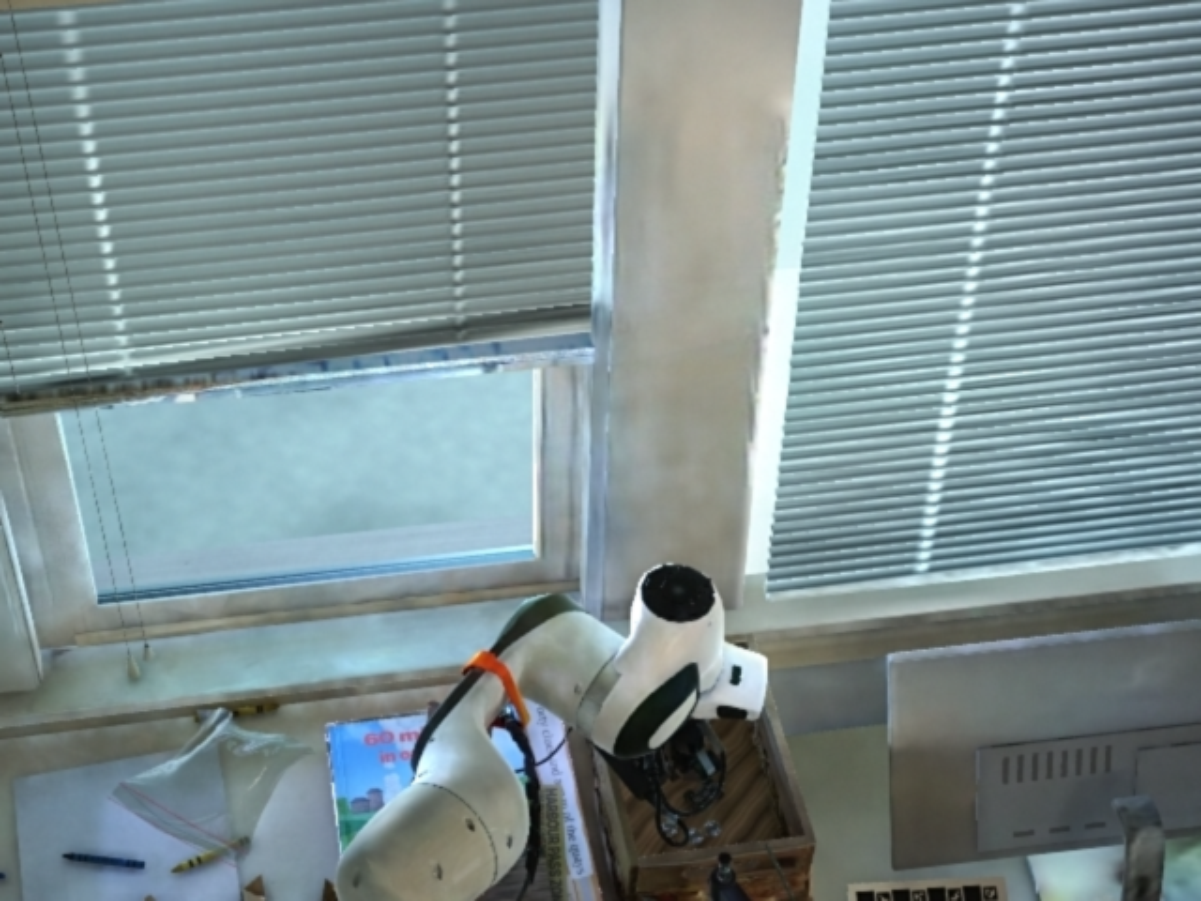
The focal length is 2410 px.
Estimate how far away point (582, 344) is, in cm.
231.3
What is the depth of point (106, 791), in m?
2.54
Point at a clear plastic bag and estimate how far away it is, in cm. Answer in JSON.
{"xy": [192, 809], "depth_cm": 247.0}
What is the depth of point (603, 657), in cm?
219.3
